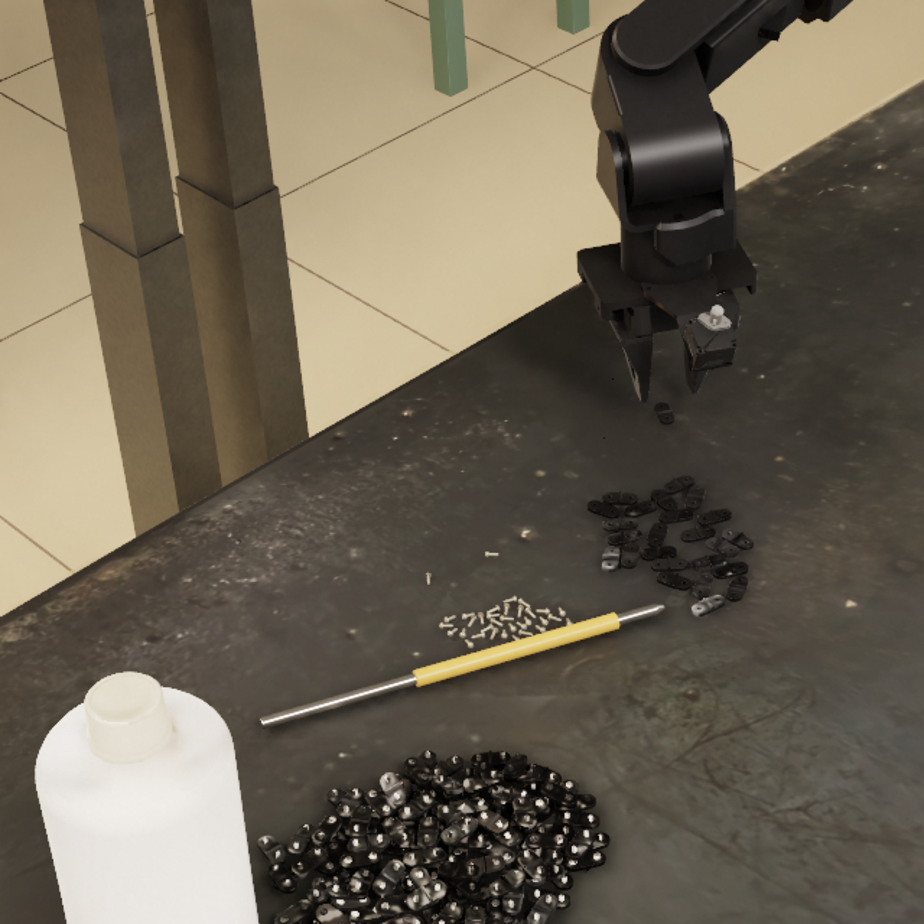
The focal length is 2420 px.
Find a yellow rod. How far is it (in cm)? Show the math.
Position in the image: (547, 638)
Opposite edges: (260, 723), (663, 606)
Span in the image = √((663 − 260)² + (723 − 606)²) = 420 px
True span ≈ 24.9 cm
Distance from the camera = focal length × true span ÷ span in the image = 2420 × 24.9 ÷ 420 = 143.5 cm
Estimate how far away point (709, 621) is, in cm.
143.8
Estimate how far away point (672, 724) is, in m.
1.371
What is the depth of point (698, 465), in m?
1.557
